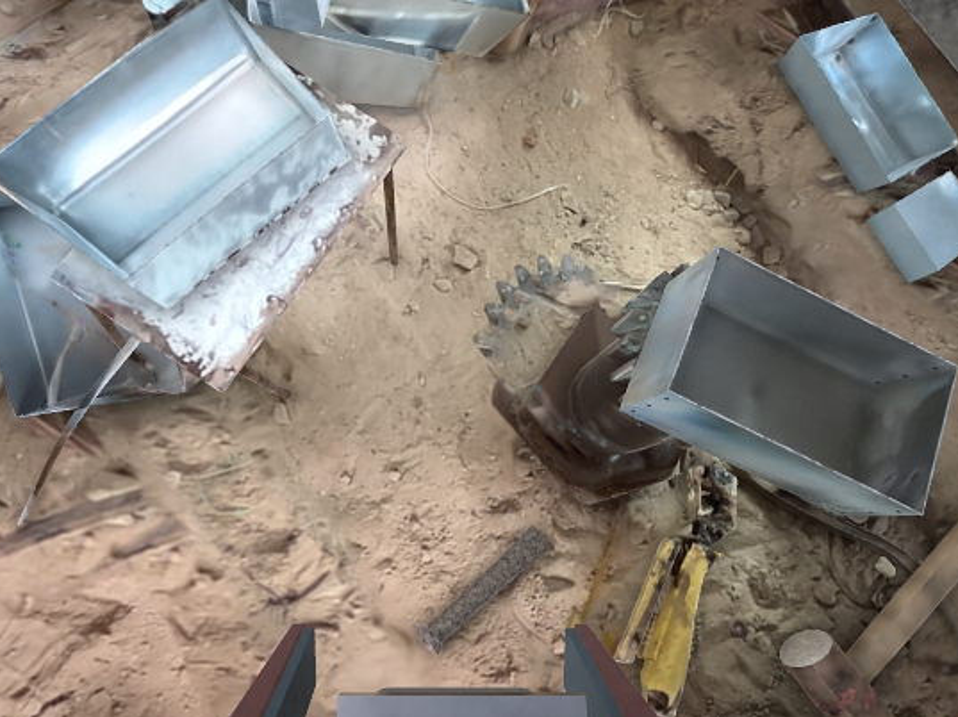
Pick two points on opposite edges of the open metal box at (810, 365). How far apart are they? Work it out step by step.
Actual size: about 10.2 cm
Opposite edges: (757, 476), (840, 305)
Apparent size = sqrt((840 - 757)^2 + (476 - 305)^2) = 190 px
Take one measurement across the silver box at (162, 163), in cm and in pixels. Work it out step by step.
Actual size: about 16.6 cm
Opposite edges: (69, 241), (285, 63)
Apparent size = sqrt((285 - 69)^2 + (241 - 63)^2) = 280 px
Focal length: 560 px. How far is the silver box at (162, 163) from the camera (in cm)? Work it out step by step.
Distance from the camera = focal length * actual size / apparent size = 560 * 16.6 / 280 = 33.2 cm
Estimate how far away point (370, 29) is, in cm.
42.8
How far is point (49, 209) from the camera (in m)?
0.319
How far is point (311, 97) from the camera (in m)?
0.332
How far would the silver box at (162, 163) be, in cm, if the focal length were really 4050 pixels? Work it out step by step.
Distance from the camera = focal length * actual size / apparent size = 4050 * 16.6 / 280 = 240.1 cm
